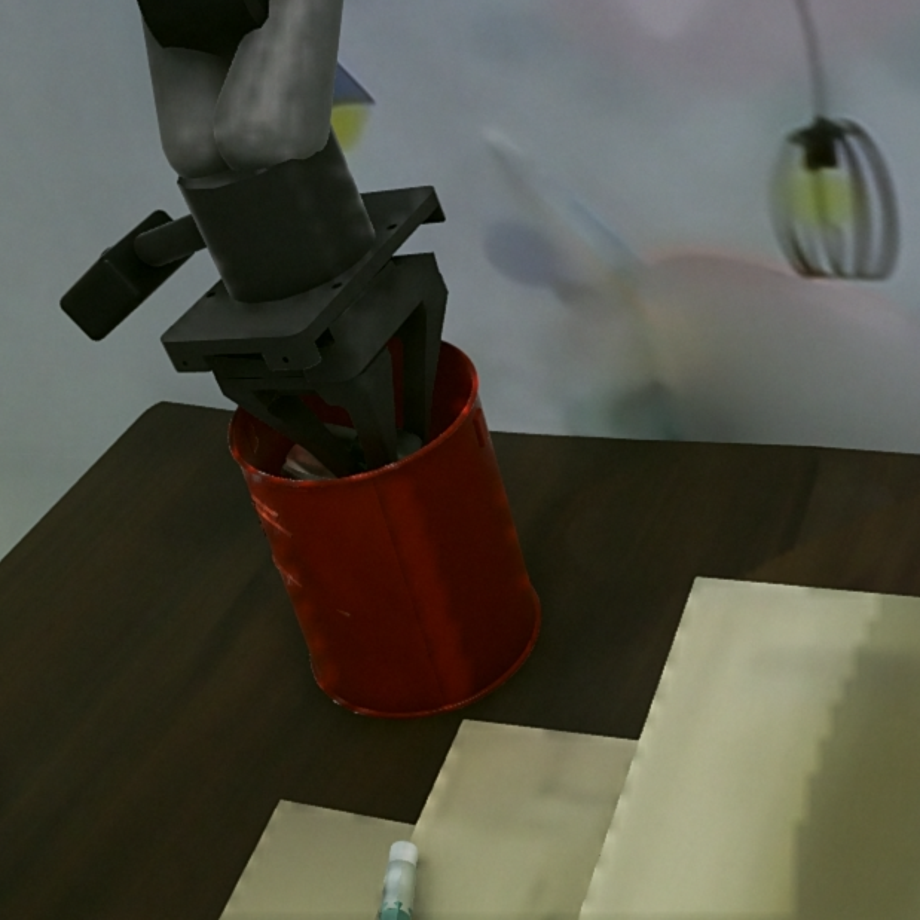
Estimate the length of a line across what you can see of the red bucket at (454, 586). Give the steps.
True span ~ 9.1 cm
Opposite edges: (282, 578), (509, 505)
Apparent span = sqrt((509 - 282)**2 + (578 - 505)**2) = 238 px
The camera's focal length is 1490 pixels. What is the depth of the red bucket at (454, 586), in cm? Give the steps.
Distance from the camera = focal length * true span / apparent span = 1490 * 9.1 / 238 = 57.0 cm
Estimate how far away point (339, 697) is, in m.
0.598
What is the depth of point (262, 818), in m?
0.557
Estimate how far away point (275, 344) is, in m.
0.487
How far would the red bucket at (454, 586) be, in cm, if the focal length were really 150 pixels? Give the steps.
Distance from the camera = focal length * true span / apparent span = 150 * 9.1 / 238 = 5.7 cm
